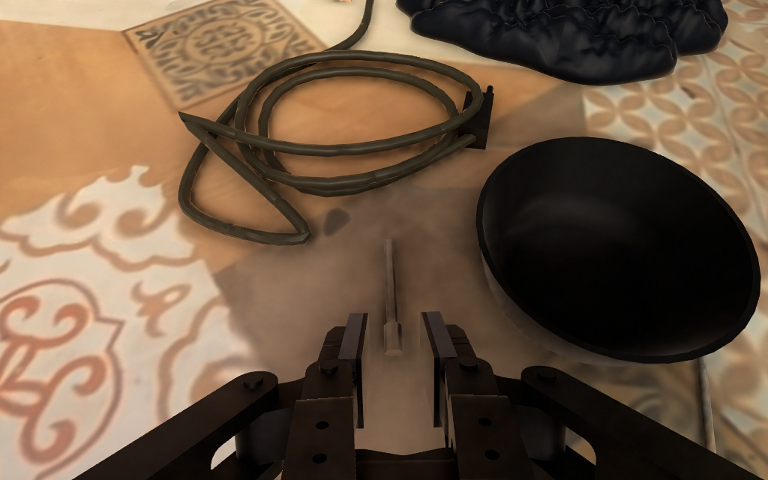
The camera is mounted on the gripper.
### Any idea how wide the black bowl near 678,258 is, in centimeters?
Just about 10.1 cm.

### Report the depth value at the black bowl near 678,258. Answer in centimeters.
It's roughly 18.8 cm from the lens.

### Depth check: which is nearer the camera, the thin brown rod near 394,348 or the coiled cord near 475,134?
The thin brown rod sits closer.

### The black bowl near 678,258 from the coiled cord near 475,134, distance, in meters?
I'd say 0.113 m.

